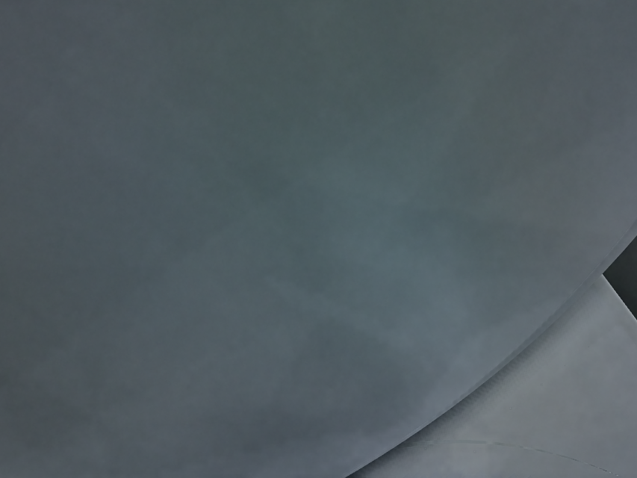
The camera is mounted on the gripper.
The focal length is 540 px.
Question: Is the spot at 520,398 less than 3cm out from the lens?
(a) Yes
(b) No
Answer: (b) No

Question: which one closer to camera, the spot at 334,32 or the spot at 581,306?
(a) the spot at 581,306
(b) the spot at 334,32
Answer: (b) the spot at 334,32

Question: How far is the spot at 445,419 from where the picture was taken?
(a) 7.5cm
(b) 4.9cm
(c) 3.2cm
Answer: (a) 7.5cm

Question: Hey, which is nearer the camera, the spot at 272,278 or the spot at 629,340?
(a) the spot at 629,340
(b) the spot at 272,278
Answer: (b) the spot at 272,278

Question: Looking at this photo, what's the depth of the spot at 414,52?
Answer: 2.7cm

Question: How much distance lies between the spot at 445,419 and the spot at 520,398, point to point?
Answer: 1.1cm

